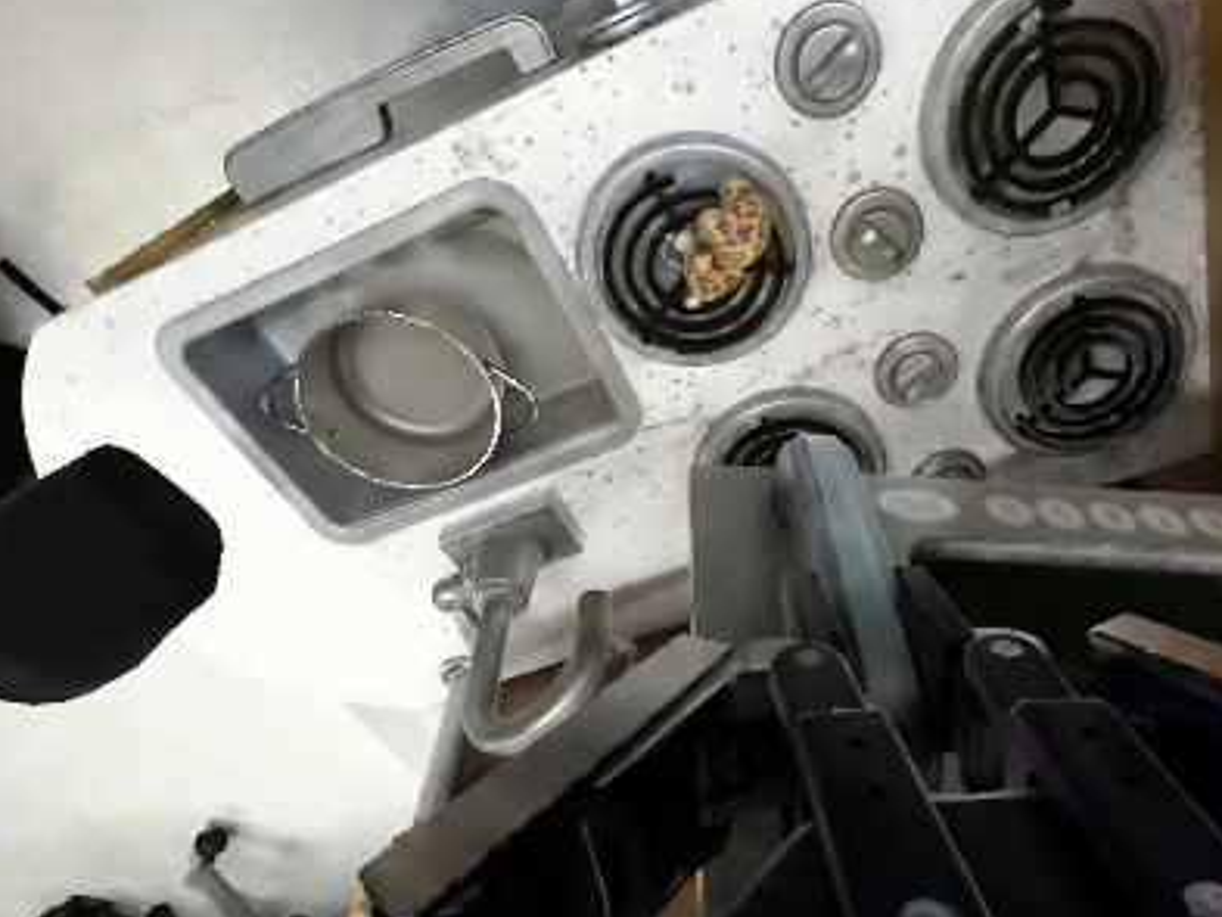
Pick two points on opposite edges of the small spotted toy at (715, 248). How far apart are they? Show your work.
Actual size ≈ 5.5 cm
Edges: (686, 276), (764, 202)
Size in the image = √((764 − 686)² + (276 − 202)²) = 108 px
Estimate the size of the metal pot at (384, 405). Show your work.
Actual size ≈ 13.3 cm
Edges: (336, 320), (459, 479)
Size in the image = √((459 − 336)² + (479 − 320)²) = 201 px
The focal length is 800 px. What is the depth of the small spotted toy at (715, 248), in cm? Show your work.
Depth = focal length × actual size ÷ size in the image = 800 × 5.5 ÷ 108 = 40.7 cm
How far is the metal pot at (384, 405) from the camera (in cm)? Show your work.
Depth = focal length × actual size ÷ size in the image = 800 × 13.3 ÷ 201 = 52.9 cm
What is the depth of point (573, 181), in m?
0.434
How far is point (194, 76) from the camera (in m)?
0.894
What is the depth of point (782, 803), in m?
0.123
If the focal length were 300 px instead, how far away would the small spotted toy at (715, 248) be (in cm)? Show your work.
Depth = focal length × actual size ÷ size in the image = 300 × 5.5 ÷ 108 = 15.3 cm
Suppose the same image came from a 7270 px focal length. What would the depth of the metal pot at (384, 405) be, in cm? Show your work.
Depth = focal length × actual size ÷ size in the image = 7270 × 13.3 ÷ 201 = 481.0 cm
